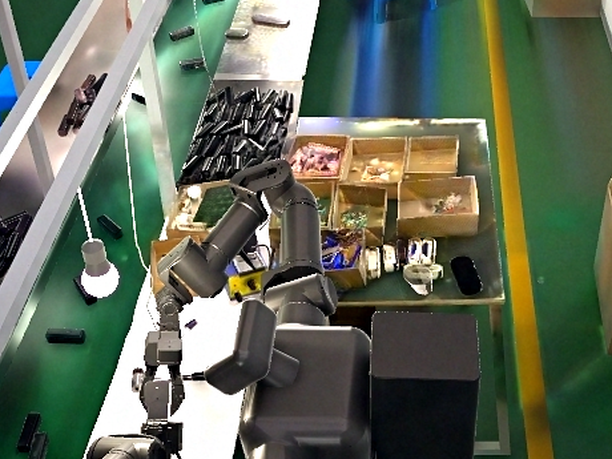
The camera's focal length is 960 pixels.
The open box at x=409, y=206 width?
around 0.23m
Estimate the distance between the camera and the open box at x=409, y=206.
around 2.80m
